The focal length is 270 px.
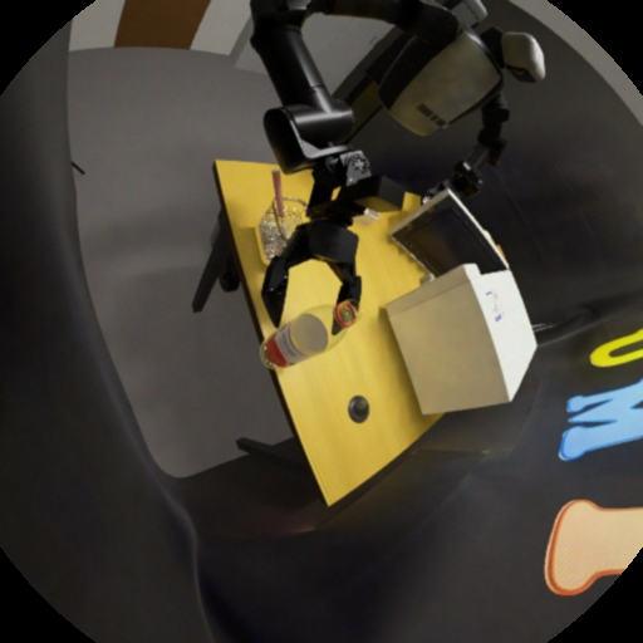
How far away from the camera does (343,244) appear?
0.367 metres

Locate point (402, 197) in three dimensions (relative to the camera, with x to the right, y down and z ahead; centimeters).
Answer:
(9.3, -14.1, 27.8)

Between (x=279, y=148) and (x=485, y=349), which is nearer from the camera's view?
(x=279, y=148)

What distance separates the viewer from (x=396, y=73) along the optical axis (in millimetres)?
460

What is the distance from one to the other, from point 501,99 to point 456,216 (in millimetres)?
469

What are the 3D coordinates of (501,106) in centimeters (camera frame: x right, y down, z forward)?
(56.1, -67.1, 51.6)

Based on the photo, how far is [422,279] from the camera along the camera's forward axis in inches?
23.75

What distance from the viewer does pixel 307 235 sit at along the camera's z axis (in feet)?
1.133

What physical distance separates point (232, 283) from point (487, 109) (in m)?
1.191

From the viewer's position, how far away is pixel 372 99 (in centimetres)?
67.9

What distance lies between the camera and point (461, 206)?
63.0 cm

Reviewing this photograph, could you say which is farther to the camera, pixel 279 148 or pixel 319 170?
pixel 319 170

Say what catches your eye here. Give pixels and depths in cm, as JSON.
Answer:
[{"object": "black round disc", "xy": [361, 405], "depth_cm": 55.3}, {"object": "white microwave oven", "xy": [489, 330], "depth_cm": 46.1}]

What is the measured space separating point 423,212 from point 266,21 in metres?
0.620

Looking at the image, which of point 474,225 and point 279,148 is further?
point 474,225

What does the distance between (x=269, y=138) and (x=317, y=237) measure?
17.6 centimetres

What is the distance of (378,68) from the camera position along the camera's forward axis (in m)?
0.529

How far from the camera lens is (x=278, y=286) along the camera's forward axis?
1.131 feet
